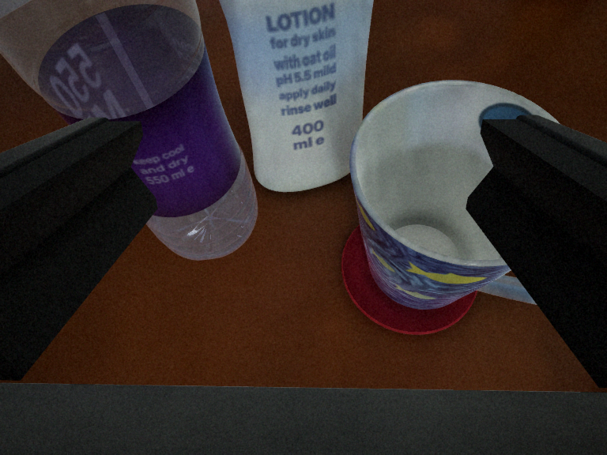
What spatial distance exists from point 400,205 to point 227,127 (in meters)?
0.127

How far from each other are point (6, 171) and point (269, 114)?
18.8cm

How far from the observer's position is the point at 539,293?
0.067 meters

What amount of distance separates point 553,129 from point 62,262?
0.091 meters

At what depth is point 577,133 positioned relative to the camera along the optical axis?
0.075 m

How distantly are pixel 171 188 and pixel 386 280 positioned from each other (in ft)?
0.401

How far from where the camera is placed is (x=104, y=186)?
8.4 cm

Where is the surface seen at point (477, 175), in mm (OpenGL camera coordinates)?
(98, 29, -232)

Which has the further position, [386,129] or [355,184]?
[386,129]

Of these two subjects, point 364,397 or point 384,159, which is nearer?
point 364,397

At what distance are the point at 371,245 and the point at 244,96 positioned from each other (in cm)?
11.4

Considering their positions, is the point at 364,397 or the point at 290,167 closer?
the point at 364,397

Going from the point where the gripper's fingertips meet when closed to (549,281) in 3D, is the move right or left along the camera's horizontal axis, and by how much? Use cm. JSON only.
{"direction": "right", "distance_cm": 3.7}

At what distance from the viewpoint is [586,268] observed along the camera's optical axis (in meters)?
0.060

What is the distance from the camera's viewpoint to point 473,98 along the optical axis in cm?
20.1

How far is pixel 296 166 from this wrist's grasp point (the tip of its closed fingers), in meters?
0.175

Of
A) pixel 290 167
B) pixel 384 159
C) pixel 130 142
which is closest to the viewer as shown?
pixel 130 142

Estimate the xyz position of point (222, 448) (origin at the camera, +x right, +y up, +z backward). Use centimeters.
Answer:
(-0.5, -1.2, -2.3)

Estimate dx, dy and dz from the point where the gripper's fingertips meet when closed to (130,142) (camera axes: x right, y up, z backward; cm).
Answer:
(-3.8, -0.2, 2.0)

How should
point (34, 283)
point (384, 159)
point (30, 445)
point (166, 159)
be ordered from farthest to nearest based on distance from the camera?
point (384, 159) > point (166, 159) > point (34, 283) > point (30, 445)

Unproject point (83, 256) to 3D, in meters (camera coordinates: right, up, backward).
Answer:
(-0.038, -0.005, -0.072)

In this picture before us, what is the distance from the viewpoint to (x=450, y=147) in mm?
228

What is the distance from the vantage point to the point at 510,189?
0.279 feet

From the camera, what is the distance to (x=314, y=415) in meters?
0.024

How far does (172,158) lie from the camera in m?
0.167

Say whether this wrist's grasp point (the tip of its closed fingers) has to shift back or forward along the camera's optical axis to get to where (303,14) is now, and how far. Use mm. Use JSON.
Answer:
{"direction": "forward", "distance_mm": 83}

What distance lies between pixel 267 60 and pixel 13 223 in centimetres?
17.6
